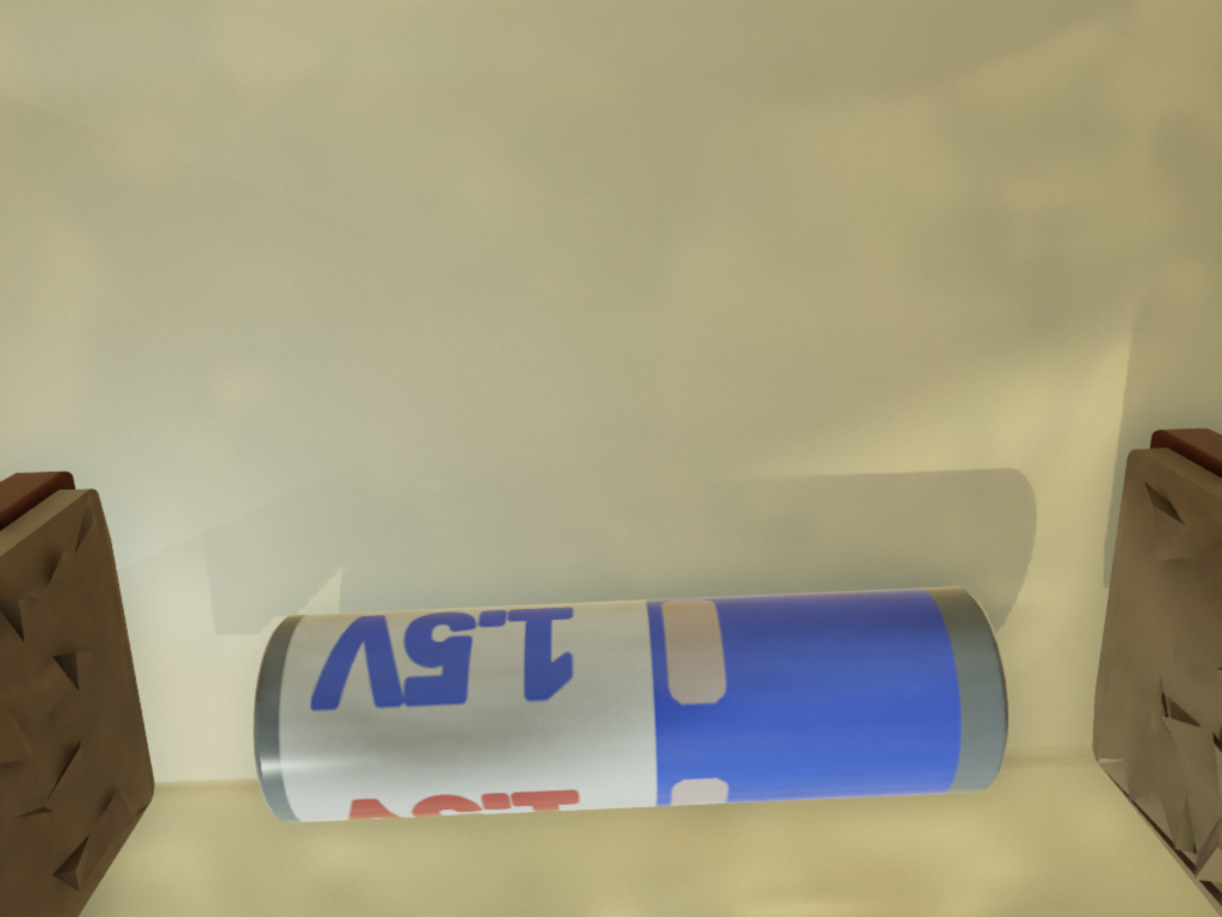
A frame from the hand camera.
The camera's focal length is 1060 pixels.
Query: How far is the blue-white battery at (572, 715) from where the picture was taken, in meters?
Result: About 0.067 m
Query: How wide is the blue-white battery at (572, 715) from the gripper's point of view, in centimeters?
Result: About 1.4 cm
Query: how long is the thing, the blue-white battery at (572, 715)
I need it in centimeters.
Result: About 4.8 cm
